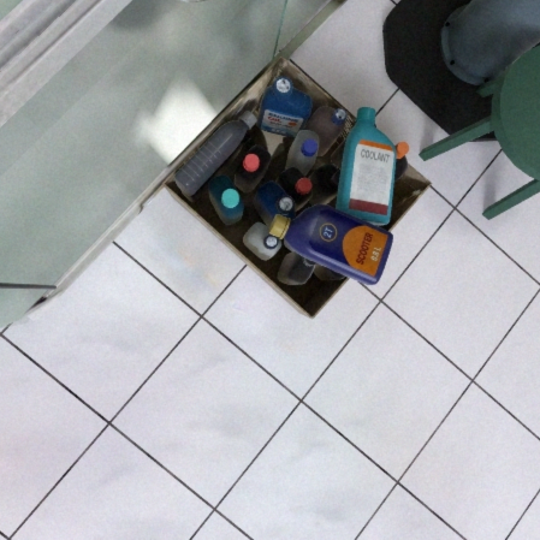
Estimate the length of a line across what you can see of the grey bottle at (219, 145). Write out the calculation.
Real size ≈ 19.7 cm
Endpoints: (180, 188), (243, 120)
Size in pixels = sqrt((243 - 180)^2 + (188 - 120)^2) = 93 px
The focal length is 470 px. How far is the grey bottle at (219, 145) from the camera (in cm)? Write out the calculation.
Distance = focal length * real size / size in pixels = 470 * 19.7 / 93 = 99.6 cm
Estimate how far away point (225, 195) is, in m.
0.932
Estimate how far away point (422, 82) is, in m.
1.183
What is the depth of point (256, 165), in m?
0.950
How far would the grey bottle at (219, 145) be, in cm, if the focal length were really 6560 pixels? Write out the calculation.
Distance = focal length * real size / size in pixels = 6560 * 19.7 / 93 = 1389.6 cm
